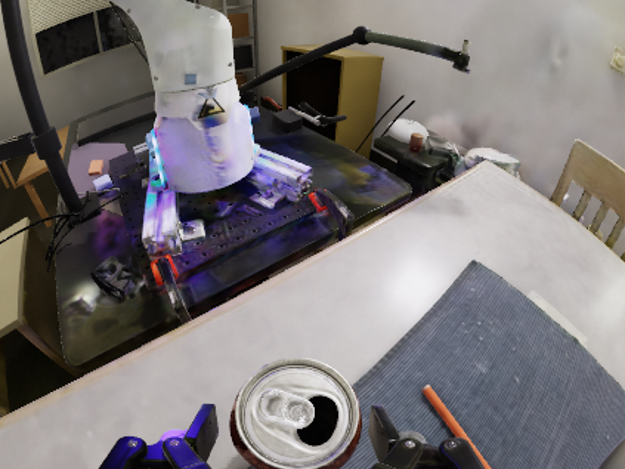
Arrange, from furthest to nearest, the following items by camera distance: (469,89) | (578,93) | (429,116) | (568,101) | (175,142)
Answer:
(429,116) → (469,89) → (568,101) → (578,93) → (175,142)

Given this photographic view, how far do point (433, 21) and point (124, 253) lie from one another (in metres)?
1.711

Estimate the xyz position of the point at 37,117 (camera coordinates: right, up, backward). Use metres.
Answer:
(-0.419, 0.191, -0.287)

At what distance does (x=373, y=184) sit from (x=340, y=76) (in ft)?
4.172

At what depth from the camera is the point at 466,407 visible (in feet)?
0.701

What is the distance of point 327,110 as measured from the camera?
5.740 feet

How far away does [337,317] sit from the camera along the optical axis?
0.952 ft

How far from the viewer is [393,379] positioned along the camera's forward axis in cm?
23.8

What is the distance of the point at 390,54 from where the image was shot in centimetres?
152.7

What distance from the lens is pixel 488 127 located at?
4.145 ft

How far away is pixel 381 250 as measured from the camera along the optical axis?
36.4 cm

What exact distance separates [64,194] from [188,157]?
10.83 inches

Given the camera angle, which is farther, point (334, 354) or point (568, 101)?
point (568, 101)

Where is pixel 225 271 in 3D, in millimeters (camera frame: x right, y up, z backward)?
(-109, -46, -354)

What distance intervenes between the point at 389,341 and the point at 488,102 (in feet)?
4.771

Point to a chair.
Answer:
(585, 170)

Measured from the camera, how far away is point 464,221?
421mm

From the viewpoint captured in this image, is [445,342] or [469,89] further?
[469,89]
